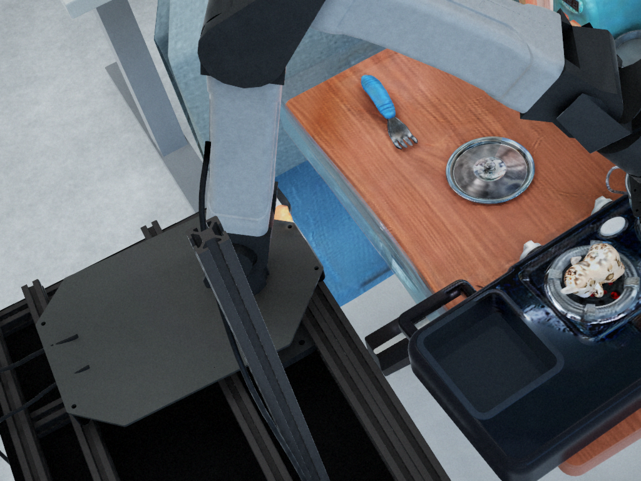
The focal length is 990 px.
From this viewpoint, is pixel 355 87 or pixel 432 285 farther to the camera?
pixel 355 87

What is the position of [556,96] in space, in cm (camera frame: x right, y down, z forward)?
(17.1, -10.5, 72.0)

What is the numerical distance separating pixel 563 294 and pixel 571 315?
0.070ft

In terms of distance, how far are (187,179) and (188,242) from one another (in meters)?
1.073

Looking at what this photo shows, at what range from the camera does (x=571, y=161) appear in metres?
1.110

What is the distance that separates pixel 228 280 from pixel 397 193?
0.565m

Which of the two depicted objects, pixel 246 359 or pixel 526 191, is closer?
pixel 246 359

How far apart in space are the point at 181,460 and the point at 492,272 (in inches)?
14.64

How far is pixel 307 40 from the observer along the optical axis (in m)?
1.315

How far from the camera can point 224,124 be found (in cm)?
78.6

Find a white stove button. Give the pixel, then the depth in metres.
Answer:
[613, 222], 0.997 metres

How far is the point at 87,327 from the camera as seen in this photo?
3.250 ft

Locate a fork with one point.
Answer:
(371,89)

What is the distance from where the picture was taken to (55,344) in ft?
3.227

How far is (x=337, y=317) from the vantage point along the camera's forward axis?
98.3 centimetres

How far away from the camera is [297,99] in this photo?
49.03 inches

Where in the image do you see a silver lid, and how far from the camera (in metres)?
[499, 163], 1.120 metres

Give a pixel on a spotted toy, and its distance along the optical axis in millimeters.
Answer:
(599, 255), 937 millimeters

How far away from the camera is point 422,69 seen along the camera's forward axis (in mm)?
1237

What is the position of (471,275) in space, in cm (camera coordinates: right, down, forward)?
(15.9, 3.7, 104.3)

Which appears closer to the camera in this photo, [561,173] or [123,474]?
[123,474]
